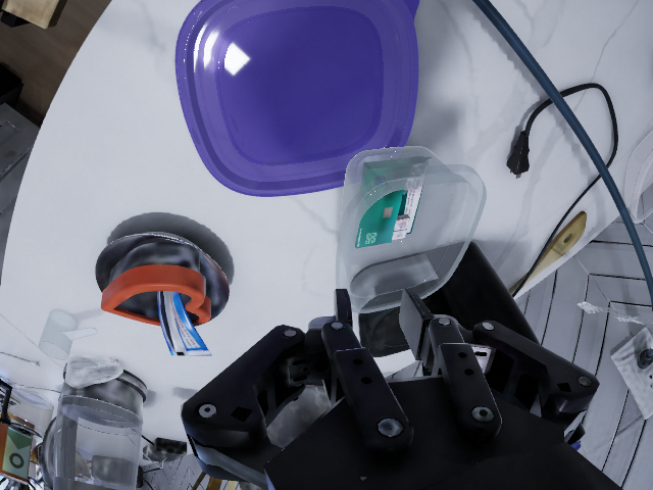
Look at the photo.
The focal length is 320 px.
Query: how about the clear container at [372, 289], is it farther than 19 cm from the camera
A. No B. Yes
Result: B
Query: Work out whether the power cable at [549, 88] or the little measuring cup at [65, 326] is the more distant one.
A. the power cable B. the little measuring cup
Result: B
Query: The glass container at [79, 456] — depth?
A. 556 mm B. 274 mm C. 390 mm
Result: B
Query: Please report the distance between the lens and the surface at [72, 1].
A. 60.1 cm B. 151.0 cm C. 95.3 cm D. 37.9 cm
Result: A
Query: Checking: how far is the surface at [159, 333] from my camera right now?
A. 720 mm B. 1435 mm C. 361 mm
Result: C
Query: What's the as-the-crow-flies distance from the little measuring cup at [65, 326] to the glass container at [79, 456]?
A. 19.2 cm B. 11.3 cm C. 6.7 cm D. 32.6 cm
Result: A
